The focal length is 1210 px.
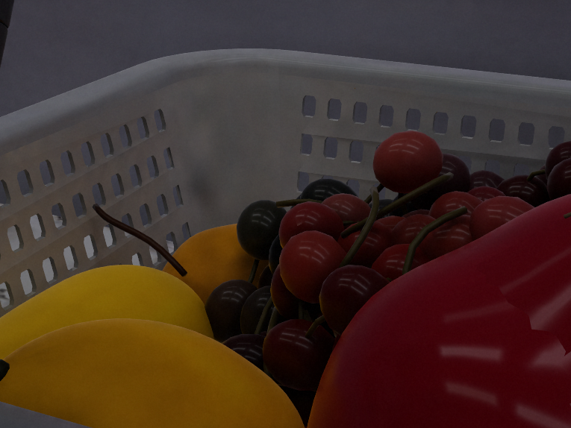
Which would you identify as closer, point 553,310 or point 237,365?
point 553,310

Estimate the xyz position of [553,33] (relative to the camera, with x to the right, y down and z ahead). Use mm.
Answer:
(100, -67, 446)

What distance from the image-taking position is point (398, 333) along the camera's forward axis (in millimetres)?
202

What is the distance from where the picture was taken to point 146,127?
1.366ft

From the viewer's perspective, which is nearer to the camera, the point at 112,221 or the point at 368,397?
the point at 368,397

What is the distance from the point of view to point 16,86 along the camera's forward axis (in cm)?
59.3

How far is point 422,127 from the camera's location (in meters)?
0.42

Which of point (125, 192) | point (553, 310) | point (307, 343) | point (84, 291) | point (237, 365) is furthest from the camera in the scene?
point (125, 192)

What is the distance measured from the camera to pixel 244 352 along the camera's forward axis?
29.8 cm

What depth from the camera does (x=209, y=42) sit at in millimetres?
527

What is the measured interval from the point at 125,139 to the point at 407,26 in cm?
16.0

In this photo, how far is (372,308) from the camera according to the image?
0.22 meters

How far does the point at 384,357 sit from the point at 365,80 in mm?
236

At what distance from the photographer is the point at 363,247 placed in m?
0.30

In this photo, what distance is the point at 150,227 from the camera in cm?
41.3

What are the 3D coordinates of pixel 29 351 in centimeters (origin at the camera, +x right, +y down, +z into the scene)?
(-5.1, 2.7, 24.2)

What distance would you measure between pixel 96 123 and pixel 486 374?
23.1 cm

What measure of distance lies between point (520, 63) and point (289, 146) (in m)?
0.10

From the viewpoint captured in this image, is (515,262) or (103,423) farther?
(103,423)

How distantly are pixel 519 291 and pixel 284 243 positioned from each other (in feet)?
0.40

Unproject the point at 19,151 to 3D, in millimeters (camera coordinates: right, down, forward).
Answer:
(-79, -18, 360)

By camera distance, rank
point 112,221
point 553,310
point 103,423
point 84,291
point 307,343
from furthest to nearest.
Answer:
1. point 112,221
2. point 84,291
3. point 307,343
4. point 103,423
5. point 553,310
